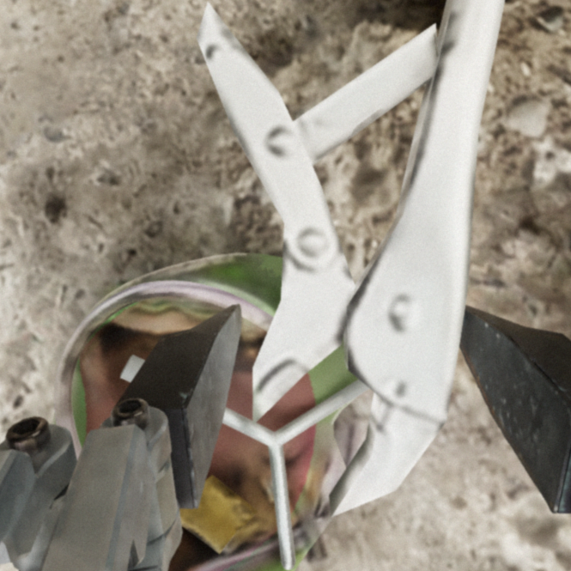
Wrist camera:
the point at (450,349) camera depth:
5 inches.
the silver locking pliers @ (397,300) range from camera:
4 inches.
the point at (183,451) camera range:
3 inches.
the point at (181,284) depth (from camera):
8 inches.
the point at (396,433) behind the point at (28,421) (depth):
2 inches.
the point at (247,361) depth estimate:
8 inches.
